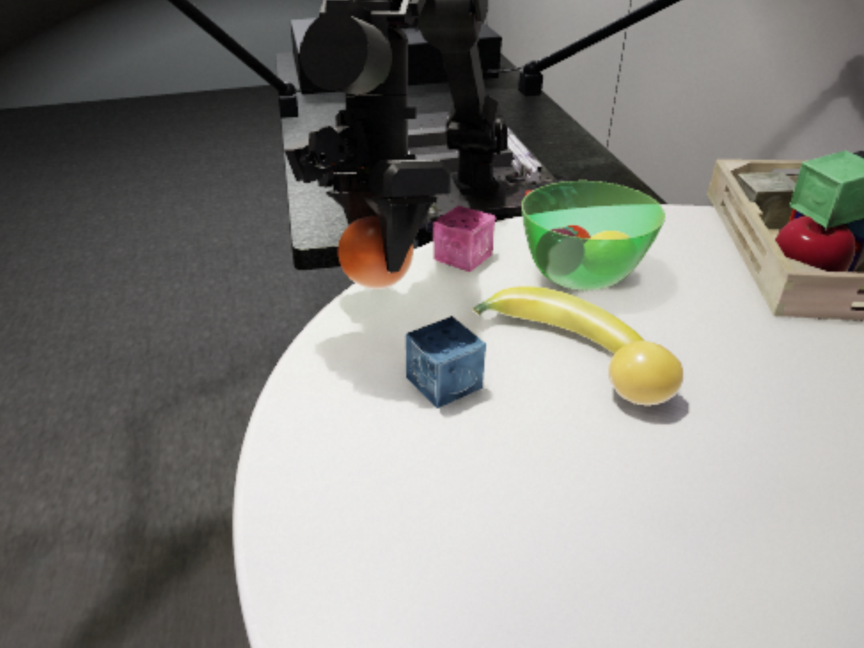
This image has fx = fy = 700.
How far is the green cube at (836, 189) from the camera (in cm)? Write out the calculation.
Real size: about 8.4 cm
Opposite edges: (823, 225), (850, 152)
Size in pixels = sqrt((850 - 823)^2 + (225 - 152)^2) = 78 px
Depth = focal length * real size / size in pixels = 700 * 8.4 / 78 = 75.4 cm
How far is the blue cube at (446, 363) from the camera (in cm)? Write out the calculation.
Real size: about 7.4 cm
Opposite edges: (431, 323), (460, 397)
Size in pixels = sqrt((460 - 431)^2 + (397 - 323)^2) = 79 px
Depth = focal length * real size / size in pixels = 700 * 7.4 / 79 = 65.6 cm
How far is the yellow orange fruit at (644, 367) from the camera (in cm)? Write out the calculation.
Real size: about 5.5 cm
Opposite edges: (644, 341), (644, 404)
Size in pixels = 404 - 341 = 63 px
Depth = focal length * real size / size in pixels = 700 * 5.5 / 63 = 61.1 cm
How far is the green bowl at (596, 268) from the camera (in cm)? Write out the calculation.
Real size: about 13.1 cm
Opposite edges: (526, 236), (656, 236)
Size in pixels = 656 - 526 = 130 px
Depth = focal length * real size / size in pixels = 700 * 13.1 / 130 = 70.5 cm
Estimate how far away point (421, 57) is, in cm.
163.6
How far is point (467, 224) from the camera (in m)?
0.820
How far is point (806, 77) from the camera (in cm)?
147.7
